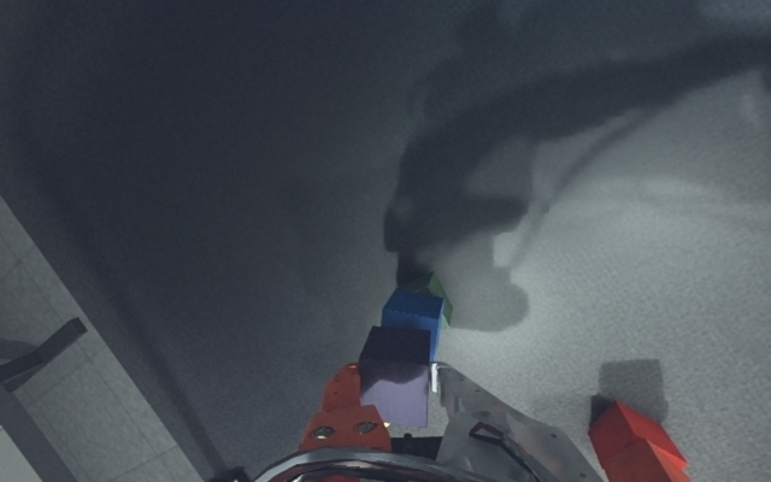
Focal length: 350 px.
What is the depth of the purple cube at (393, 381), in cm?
14.6
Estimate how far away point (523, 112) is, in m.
0.196
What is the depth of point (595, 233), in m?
0.200
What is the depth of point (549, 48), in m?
0.186
